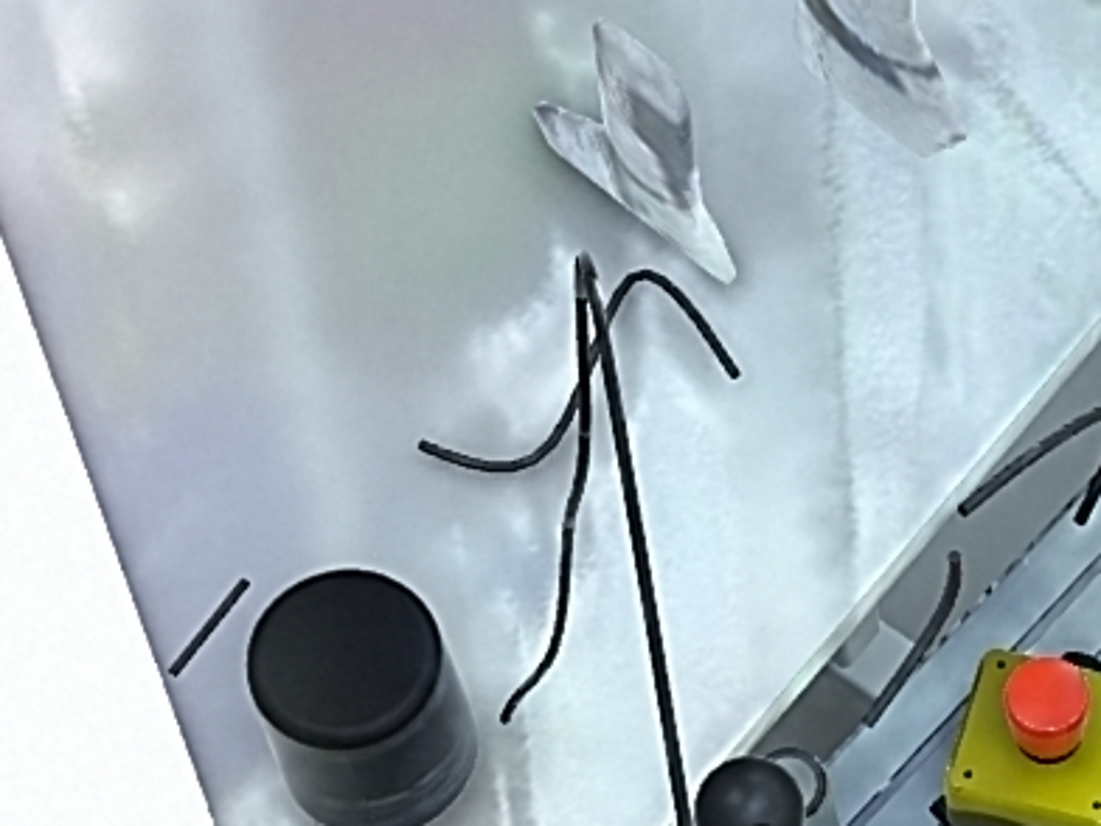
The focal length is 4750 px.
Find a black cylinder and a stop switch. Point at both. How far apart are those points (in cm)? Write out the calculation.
Black cylinder: pixel (363, 712), depth ≈ 184.6 cm
Stop switch: pixel (1051, 751), depth ≈ 197.4 cm
Gap across the image ≈ 26.8 cm
Depth gap = 197.4 - 184.6 = 12.8 cm
Distance = sqrt(gap across the image^2 + depth gap^2) = sqrt(26.8^2 + 12.8^2) = 29.7 cm
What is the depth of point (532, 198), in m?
2.047
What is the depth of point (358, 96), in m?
2.068
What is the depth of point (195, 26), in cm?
208.4
